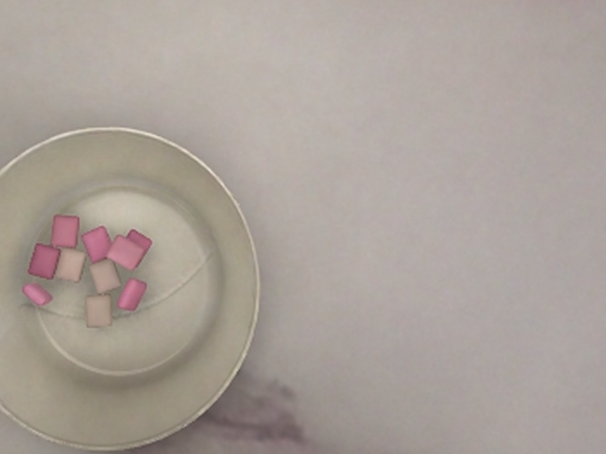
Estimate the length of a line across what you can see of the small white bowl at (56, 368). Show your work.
Actual size ~ 12.5 cm
Edges: (105, 126), (105, 450)
Apparent size = 450 - 126 = 324 px
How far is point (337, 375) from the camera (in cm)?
28.5
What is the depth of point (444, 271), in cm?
29.1
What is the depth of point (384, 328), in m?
0.29
